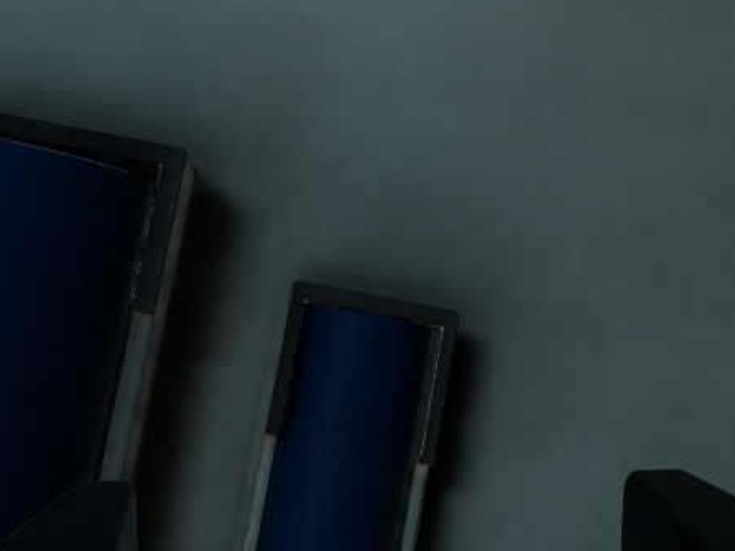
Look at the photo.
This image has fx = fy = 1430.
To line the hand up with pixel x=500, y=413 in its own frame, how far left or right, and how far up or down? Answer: 19 mm right, 15 mm down.
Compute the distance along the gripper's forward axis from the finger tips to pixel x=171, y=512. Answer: 52 mm.
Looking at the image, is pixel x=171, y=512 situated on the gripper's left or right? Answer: Left.
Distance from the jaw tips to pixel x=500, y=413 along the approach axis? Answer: 55 mm.
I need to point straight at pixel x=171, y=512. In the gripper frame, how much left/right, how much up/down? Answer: 19 mm left, 25 mm down.
